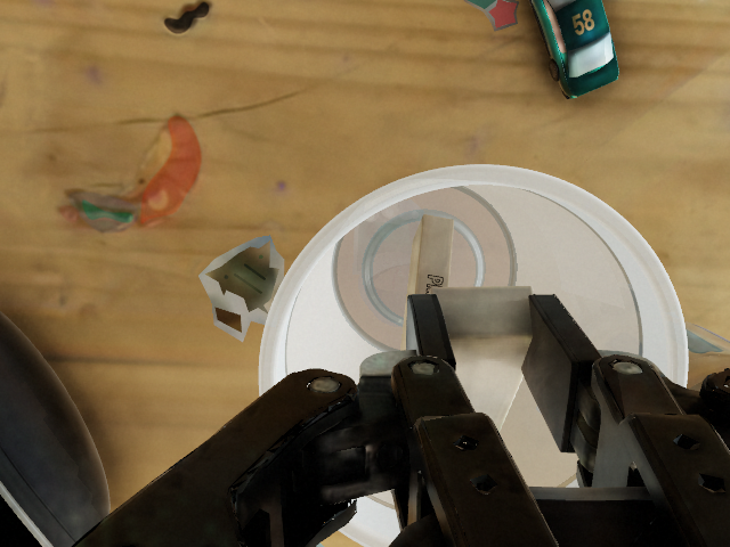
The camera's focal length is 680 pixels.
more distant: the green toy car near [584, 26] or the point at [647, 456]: The green toy car near [584, 26]
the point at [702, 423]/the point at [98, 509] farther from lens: The point at [98, 509]
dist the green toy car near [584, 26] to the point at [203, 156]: 0.17 meters
